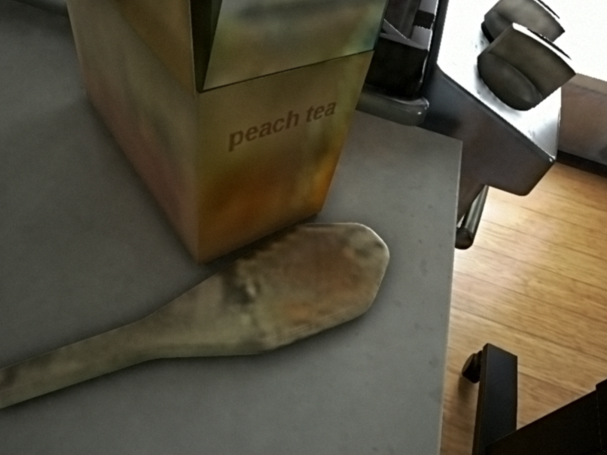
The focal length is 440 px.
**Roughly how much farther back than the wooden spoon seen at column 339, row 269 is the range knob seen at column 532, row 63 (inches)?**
4.1 inches

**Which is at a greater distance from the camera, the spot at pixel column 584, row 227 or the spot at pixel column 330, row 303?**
the spot at pixel column 584, row 227

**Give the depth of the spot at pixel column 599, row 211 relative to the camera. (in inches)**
68.6 inches

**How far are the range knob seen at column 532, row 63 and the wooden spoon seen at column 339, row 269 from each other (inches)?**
8.5 inches

